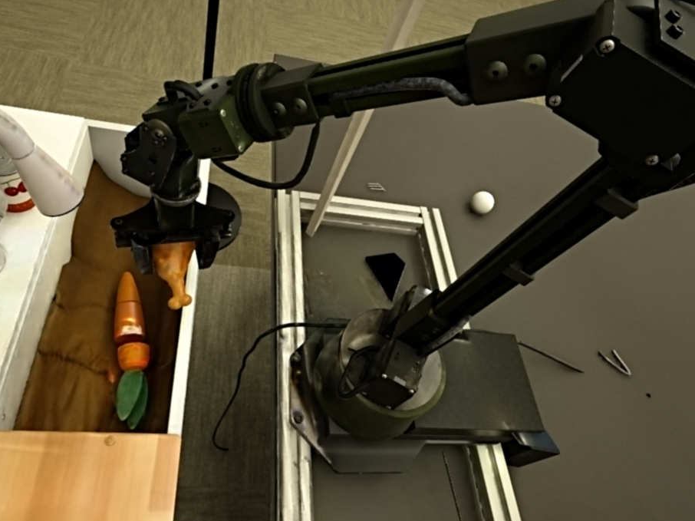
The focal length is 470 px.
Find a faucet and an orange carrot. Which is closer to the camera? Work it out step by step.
Faucet: pixel (60, 188), depth ≈ 35.8 cm
Orange carrot: pixel (128, 390), depth ≈ 52.1 cm
Depths: 35.8 < 52.1
Closer to the camera: faucet
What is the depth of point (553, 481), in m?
0.50
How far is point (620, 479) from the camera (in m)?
0.52
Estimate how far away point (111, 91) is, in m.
1.43
